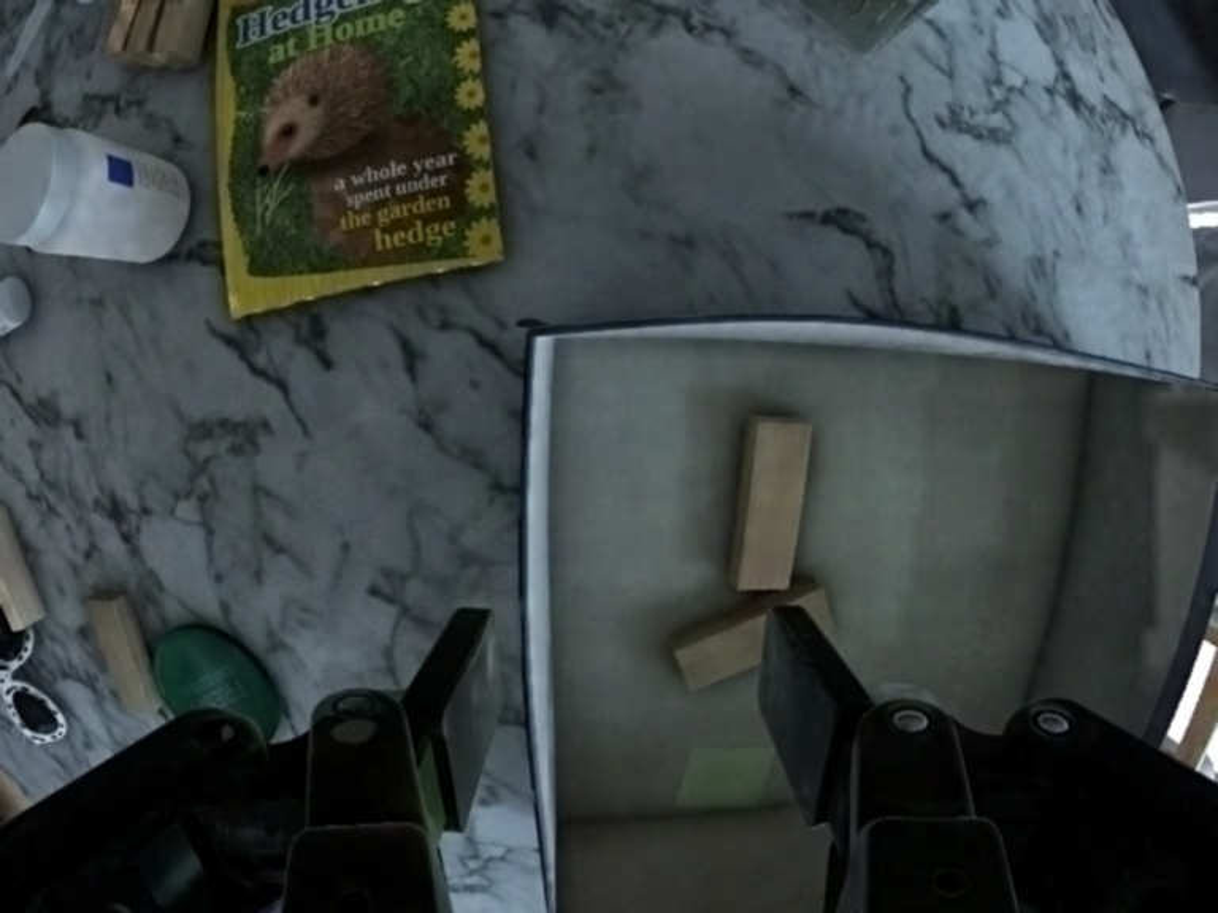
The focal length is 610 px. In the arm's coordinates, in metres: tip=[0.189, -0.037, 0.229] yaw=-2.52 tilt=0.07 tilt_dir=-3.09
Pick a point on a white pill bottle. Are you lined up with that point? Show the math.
White pill bottle: pixel (118, 206)
Going straight down, the gripper lands at: (595, 469)
Offset right in the picture ≈ -0.194 m
Offset up in the picture ≈ 0.122 m
Picture right, in the arm's axes = (cos(yaw), sin(yaw)) = (cos(-2.52), sin(-2.52)) = (-0.813, -0.582)
Picture up, in the arm's axes = (-sin(yaw), cos(yaw)) = (0.582, -0.813)
Move = offset right × picture right + offset up × picture up = -0.194 × (-0.813, -0.582) + 0.122 × (0.582, -0.813) = (0.229, 0.014) m
Target = tip + move = (0.189, -0.037) + (0.229, 0.014) = (0.418, -0.023) m
Length of the move = √(0.229² + 0.014²) = 0.229 m
Lined up (within 0.02 m)? 0.229 ≥ 0.02, so no
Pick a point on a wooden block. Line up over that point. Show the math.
Wooden block: pixel (763, 488)
Going straight down, the gripper lands at: (595, 469)
Offset right in the picture ≈ 0.071 m
Offset up in the picture ≈ -0.006 m
Picture right, in the arm's axes = (cos(yaw), sin(yaw)) = (cos(-2.52), sin(-2.52)) = (-0.813, -0.582)
Picture up, in the arm's axes = (-sin(yaw), cos(yaw)) = (0.582, -0.813)
Move = offset right × picture right + offset up × picture up = 0.071 × (-0.813, -0.582) + (-0.006) × (0.582, -0.813) = (-0.061, -0.036) m
Target = tip + move = (0.189, -0.037) + (-0.061, -0.036) = (0.128, -0.073) m
Length of the move = √((-0.061)² + (-0.036)²) = 0.071 m
Lined up to begin with (within 0.02 m)? 0.071 ≥ 0.02, so no
